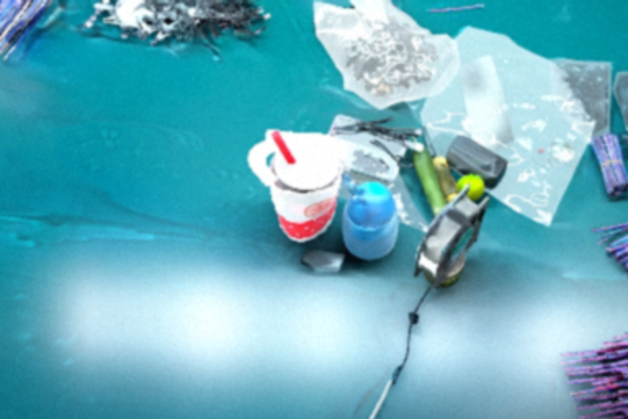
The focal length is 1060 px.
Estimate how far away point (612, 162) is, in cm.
171.2
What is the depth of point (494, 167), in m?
1.702
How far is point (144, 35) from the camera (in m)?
1.827
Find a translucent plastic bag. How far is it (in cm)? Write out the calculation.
Location: (514, 85)
Opposite edges: (440, 90), (581, 157)
Size in the image = √((581 − 440)² + (157 − 90)²) = 156 px
Real size ≈ 26.1 cm
Distance from the camera = focal length × real size ÷ size in the image = 1060 × 26.1 ÷ 156 = 177.3 cm
